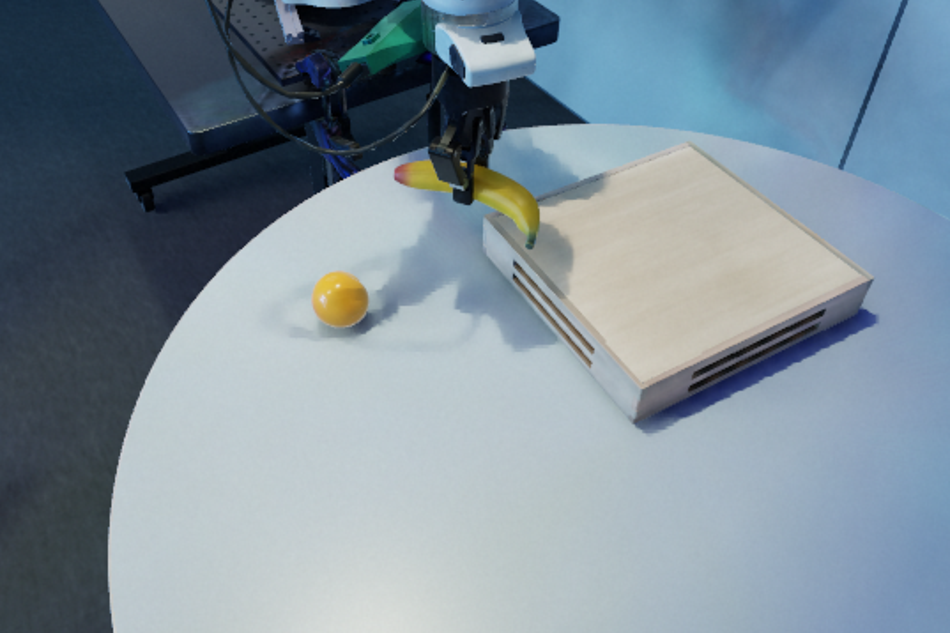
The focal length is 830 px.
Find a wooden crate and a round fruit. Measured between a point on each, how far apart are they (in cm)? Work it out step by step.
Wooden crate: at (690, 303), depth ~ 82.8 cm
Round fruit: at (340, 301), depth ~ 85.1 cm
Difference in the image plane ~ 35.2 cm
Depth difference = 85.1 - 82.8 = 2.3 cm
Distance = sqrt(difference in the image plane**2 + depth difference**2) = sqrt(35.2**2 + 2.3**2) = 35.3 cm
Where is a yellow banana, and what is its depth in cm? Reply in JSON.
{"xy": [503, 195], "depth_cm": 85.6}
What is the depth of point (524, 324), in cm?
88.3
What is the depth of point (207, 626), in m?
0.65
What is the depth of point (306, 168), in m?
2.36
